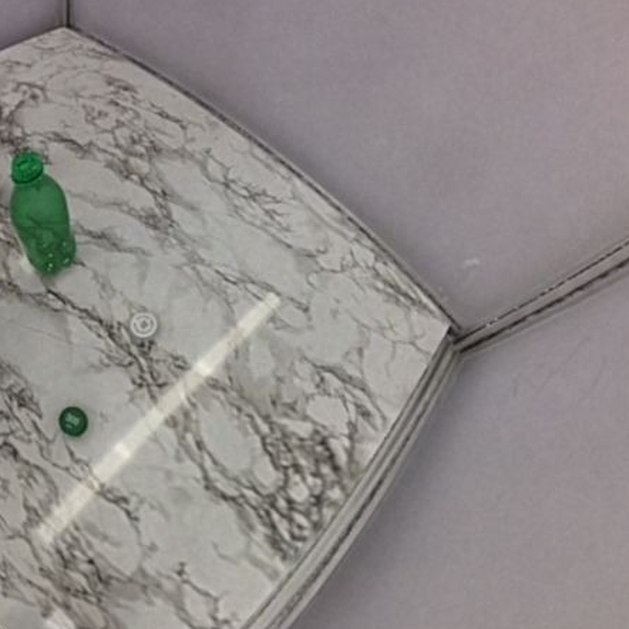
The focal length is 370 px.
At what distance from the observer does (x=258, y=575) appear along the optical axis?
0.30 m

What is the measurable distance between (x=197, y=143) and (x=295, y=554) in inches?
23.03

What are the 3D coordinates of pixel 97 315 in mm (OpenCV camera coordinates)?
(-236, -4, 353)

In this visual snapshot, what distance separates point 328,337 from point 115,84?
0.60m

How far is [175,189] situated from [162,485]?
37.9 cm

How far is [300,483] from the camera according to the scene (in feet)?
1.20

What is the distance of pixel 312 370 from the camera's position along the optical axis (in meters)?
0.43

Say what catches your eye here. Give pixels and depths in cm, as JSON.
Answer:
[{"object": "green bottle", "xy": [40, 236], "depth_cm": 27.9}]

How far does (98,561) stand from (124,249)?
13.77 inches

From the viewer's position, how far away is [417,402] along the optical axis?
525 mm

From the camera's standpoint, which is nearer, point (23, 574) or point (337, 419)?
point (23, 574)

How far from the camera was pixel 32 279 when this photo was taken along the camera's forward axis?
33.4 cm

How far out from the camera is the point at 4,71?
0.44 metres

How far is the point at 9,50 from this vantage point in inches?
18.54

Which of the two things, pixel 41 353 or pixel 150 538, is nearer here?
pixel 150 538

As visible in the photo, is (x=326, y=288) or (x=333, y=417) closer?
(x=333, y=417)

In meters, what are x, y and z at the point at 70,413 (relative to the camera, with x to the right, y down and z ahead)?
(-0.235, 0.092, 0.290)

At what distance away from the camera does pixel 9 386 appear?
0.28 meters
